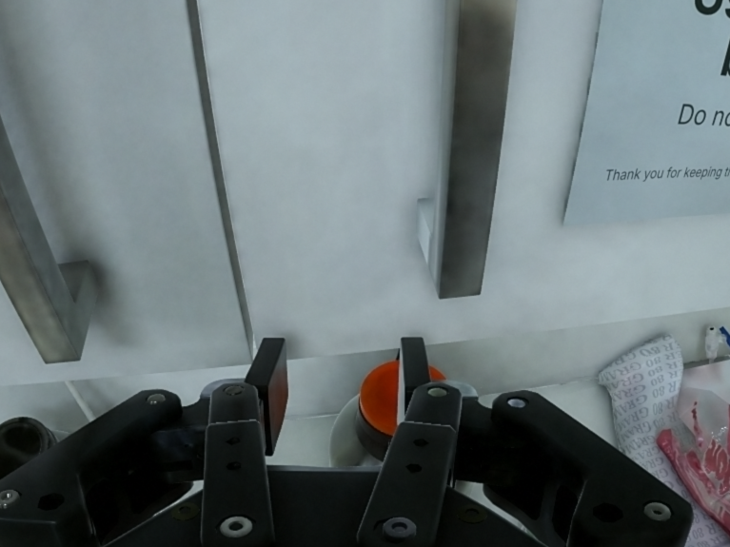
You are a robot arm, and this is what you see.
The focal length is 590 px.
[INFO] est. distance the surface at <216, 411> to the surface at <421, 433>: 5 cm.
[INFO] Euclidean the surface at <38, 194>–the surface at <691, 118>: 20 cm.
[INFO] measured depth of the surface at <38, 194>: 15 cm.
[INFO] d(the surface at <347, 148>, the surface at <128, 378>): 59 cm.
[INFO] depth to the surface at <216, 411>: 13 cm.
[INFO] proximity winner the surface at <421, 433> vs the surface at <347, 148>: The surface at <421, 433>.
